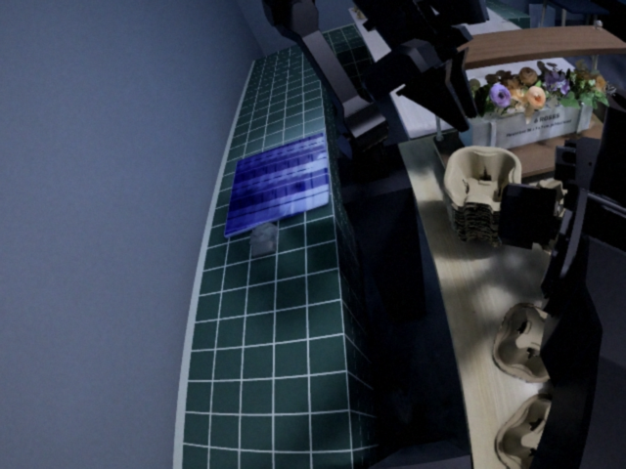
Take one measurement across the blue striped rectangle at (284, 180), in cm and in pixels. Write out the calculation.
Real span ≈ 41.5 cm
Opposite edges: (229, 200), (327, 166)
Span in the image = √((327 − 229)² + (200 − 166)²) = 104 px
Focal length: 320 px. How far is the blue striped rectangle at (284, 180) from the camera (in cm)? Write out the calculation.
Depth = focal length × real span / span in the image = 320 × 41.5 / 104 = 127.7 cm
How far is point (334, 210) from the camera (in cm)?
106.1
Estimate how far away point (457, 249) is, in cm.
48.5
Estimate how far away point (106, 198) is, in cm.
77.4
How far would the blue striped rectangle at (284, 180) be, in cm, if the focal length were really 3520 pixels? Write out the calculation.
Depth = focal length × real span / span in the image = 3520 × 41.5 / 104 = 1404.6 cm
